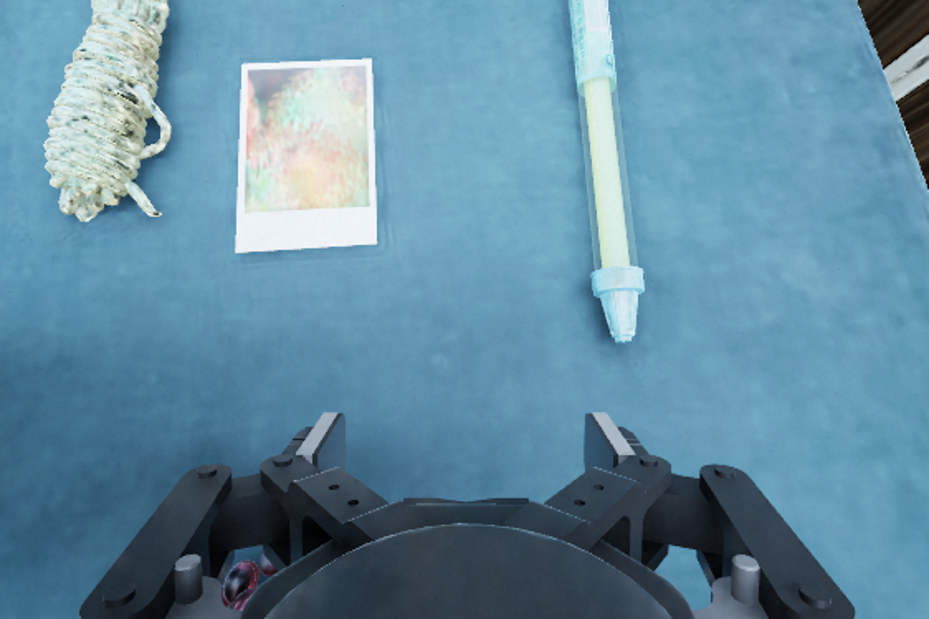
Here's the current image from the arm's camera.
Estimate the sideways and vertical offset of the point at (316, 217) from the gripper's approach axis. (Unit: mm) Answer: Left 97 millimetres, up 76 millimetres
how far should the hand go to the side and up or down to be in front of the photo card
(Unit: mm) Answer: Left 103 millimetres, up 129 millimetres
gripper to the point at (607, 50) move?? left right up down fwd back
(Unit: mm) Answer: Right 98 millimetres, up 190 millimetres, forward 196 millimetres
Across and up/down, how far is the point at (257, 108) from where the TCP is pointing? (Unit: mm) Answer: Left 143 millimetres, up 151 millimetres
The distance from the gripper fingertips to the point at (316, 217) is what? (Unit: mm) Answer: 209 millimetres
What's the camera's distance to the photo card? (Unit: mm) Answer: 380 millimetres
